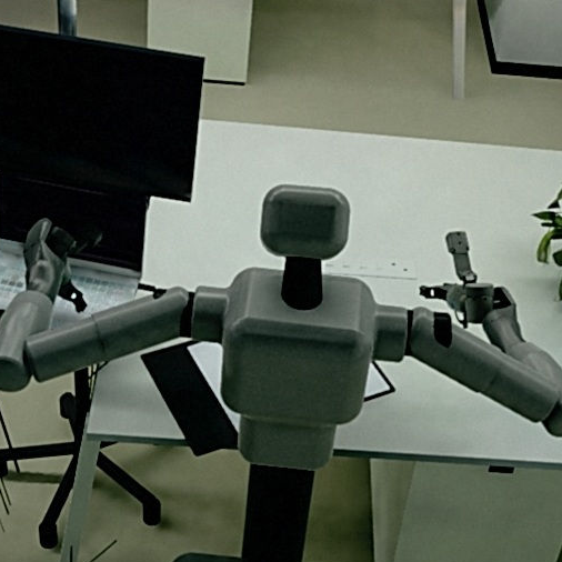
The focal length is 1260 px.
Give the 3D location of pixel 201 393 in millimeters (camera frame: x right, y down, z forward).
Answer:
(-177, 251, 2825)

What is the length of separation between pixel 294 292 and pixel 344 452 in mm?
679

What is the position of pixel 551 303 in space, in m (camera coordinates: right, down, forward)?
(0.669, 0.056, 3.140)

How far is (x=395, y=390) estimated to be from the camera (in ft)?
9.451

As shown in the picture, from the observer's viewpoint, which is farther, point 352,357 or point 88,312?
point 88,312

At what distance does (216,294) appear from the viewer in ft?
7.293

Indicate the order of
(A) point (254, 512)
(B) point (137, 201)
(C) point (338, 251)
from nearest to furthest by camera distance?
(C) point (338, 251), (A) point (254, 512), (B) point (137, 201)

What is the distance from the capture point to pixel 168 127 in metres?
2.530

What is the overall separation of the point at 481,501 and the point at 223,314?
38.35 inches

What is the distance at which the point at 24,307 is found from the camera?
2.241 metres

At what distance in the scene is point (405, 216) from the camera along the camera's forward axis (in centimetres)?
335.7

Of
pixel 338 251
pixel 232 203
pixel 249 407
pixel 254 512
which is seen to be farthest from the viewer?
pixel 232 203

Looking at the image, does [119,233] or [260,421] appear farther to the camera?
[119,233]

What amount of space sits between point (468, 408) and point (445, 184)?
2.711 ft

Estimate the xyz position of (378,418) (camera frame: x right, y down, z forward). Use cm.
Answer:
(21.5, 30.4, 281.4)

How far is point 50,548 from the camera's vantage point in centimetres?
336.2

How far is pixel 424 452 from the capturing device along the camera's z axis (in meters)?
2.750

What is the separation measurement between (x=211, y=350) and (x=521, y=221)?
3.201ft

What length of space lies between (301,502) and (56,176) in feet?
2.783

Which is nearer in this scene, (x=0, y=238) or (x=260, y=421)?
(x=260, y=421)

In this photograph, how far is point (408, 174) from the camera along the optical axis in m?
3.494

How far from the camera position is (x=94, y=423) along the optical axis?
8.988 feet

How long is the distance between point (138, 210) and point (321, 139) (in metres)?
0.948
